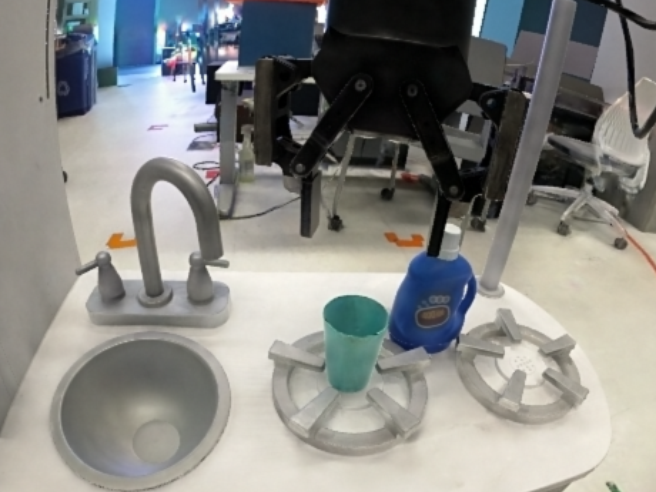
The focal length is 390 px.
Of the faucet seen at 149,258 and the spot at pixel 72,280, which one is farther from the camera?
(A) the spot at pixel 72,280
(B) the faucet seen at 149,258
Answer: A
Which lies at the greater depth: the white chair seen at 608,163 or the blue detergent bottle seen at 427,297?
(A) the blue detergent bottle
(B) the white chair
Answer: B
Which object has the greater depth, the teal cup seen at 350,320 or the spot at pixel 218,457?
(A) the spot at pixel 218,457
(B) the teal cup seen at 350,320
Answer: B
